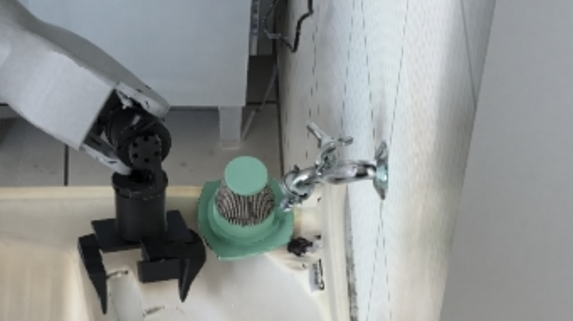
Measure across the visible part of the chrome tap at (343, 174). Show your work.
Actual size ≈ 11.0 cm
Edges: (279, 182), (388, 169)
Size in pixels = sqrt((388 - 279)^2 + (182 - 169)^2) = 110 px
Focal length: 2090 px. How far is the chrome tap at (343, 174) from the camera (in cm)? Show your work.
Distance from the camera = focal length * actual size / size in pixels = 2090 * 11.0 / 110 = 209.0 cm
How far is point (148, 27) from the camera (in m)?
3.364
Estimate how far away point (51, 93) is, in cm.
225.6
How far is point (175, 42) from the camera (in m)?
3.395
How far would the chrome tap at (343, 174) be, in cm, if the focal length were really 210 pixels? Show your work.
Distance from the camera = focal length * actual size / size in pixels = 210 * 11.0 / 110 = 21.0 cm
